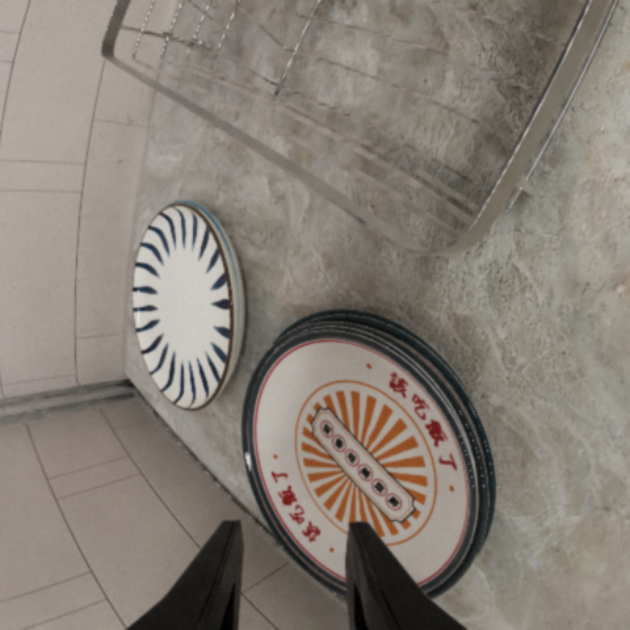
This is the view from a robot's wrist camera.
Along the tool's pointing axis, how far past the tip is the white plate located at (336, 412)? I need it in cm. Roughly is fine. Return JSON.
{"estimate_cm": 15}
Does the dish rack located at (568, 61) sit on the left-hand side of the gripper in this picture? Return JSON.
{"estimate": false}
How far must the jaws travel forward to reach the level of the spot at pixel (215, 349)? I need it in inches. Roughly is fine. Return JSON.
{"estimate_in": 10}
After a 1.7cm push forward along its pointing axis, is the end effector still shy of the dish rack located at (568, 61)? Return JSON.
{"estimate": true}
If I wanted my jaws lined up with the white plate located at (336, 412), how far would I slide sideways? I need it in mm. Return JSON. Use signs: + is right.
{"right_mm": 25}
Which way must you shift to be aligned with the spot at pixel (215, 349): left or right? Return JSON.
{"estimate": "left"}
